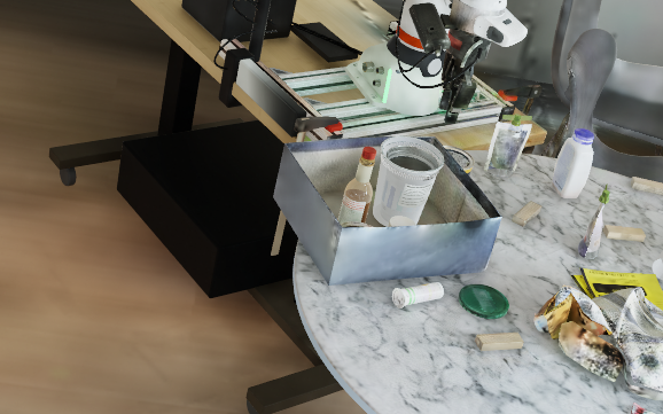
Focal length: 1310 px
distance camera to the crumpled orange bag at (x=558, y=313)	7.0 ft
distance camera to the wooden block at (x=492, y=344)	6.9 ft
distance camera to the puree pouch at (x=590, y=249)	7.9 ft
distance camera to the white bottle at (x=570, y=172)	8.3 ft
